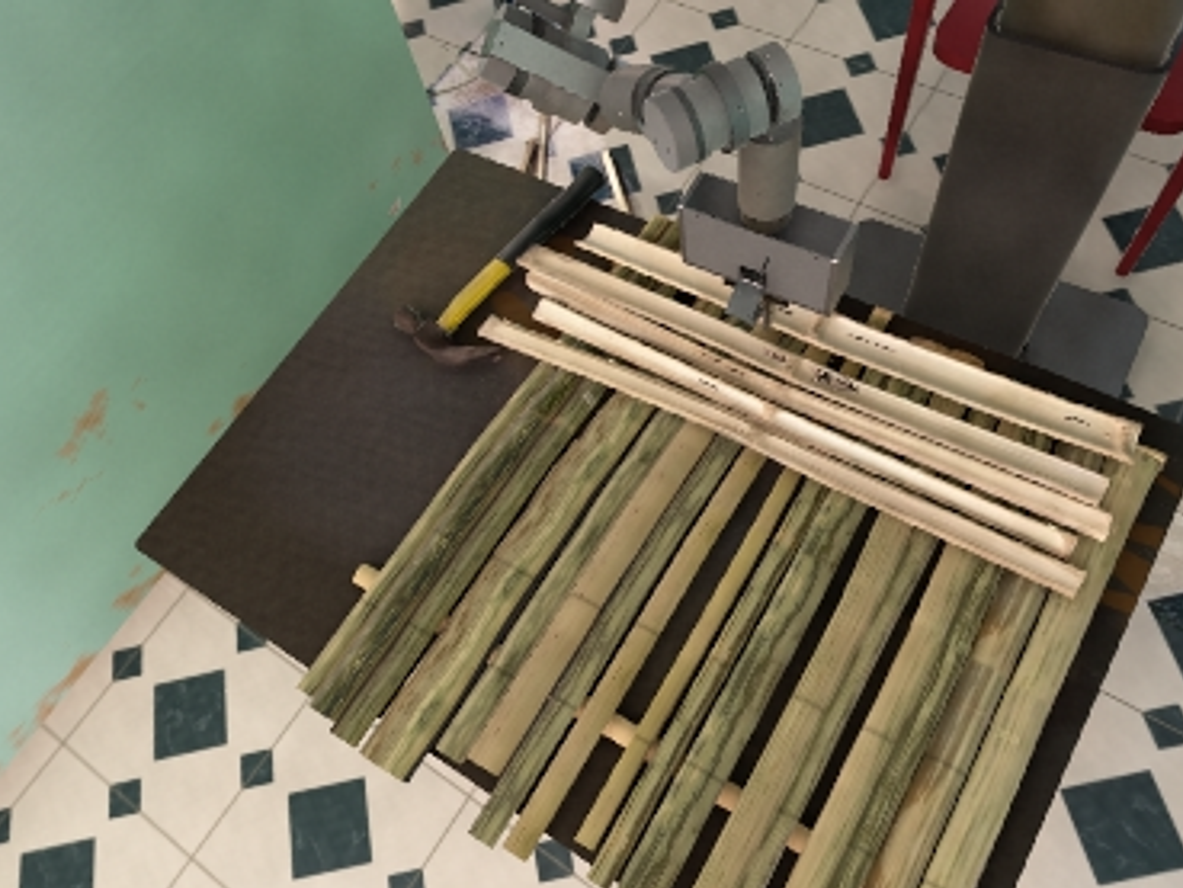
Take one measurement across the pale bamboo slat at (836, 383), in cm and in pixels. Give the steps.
Real size ≈ 64.7 cm
Edges: (522, 255), (1105, 493)
Apparent size = √((1105 - 522)² + (493 - 255)²) = 630 px
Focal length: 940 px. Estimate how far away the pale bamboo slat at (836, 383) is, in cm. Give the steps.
Distance = focal length × real size / apparent size = 940 × 64.7 / 630 = 96.5 cm
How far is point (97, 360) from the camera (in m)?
1.274
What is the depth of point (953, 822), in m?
0.779
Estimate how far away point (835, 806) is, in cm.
79.3
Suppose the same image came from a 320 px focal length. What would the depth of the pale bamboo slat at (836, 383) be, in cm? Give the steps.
Distance = focal length × real size / apparent size = 320 × 64.7 / 630 = 32.9 cm
